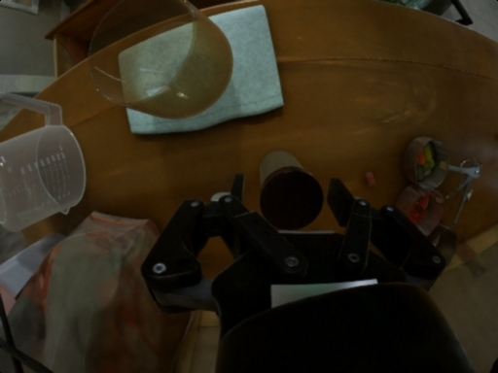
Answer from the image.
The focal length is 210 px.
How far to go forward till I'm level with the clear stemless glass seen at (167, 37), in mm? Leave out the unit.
39

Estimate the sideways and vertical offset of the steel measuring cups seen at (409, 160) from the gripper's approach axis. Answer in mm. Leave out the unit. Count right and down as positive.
(156, -12)

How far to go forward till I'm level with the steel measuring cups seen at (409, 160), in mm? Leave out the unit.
42

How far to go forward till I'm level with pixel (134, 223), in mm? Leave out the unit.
29

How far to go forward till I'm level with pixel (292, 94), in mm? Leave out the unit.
65

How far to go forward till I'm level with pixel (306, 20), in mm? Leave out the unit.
77

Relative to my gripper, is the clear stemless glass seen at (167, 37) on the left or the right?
left

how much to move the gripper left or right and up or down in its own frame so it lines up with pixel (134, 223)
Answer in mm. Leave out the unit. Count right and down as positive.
(-171, 71)

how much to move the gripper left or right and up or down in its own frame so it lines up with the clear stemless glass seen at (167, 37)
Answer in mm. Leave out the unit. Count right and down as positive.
(-105, -127)

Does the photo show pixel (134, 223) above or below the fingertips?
below

